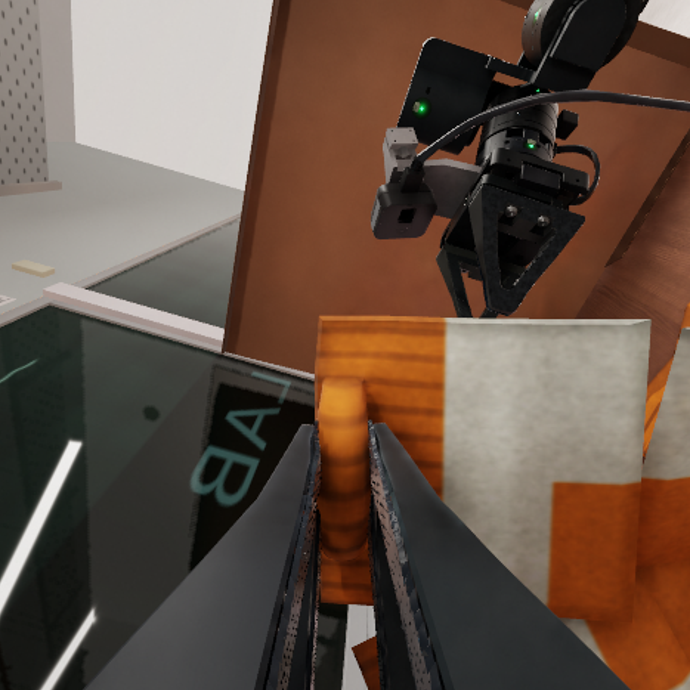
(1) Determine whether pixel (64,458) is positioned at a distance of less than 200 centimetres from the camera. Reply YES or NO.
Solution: YES.
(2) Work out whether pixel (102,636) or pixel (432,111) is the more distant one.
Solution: pixel (102,636)
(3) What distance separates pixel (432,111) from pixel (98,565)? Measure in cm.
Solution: 67.9
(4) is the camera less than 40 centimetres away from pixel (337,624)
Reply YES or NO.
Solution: NO.
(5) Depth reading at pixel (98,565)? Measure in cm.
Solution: 53.8
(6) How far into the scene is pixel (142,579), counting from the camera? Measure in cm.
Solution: 53.9
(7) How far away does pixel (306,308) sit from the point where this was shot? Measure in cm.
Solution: 91.5
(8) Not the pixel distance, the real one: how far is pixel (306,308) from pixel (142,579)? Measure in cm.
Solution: 58.8
